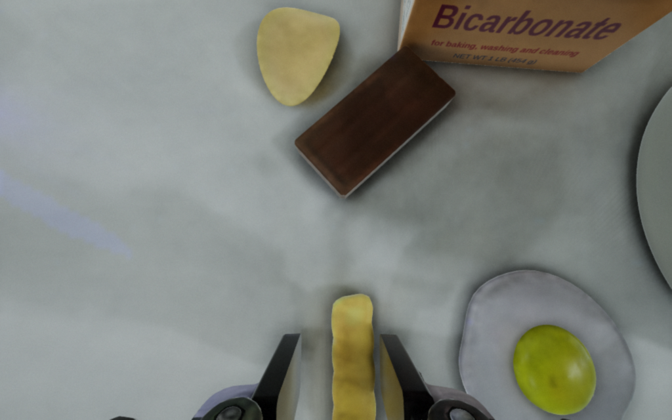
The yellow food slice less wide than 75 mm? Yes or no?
yes
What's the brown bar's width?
~33 mm
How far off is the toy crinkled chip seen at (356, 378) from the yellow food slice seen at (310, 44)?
~140 mm
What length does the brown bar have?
~68 mm
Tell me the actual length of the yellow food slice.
~47 mm
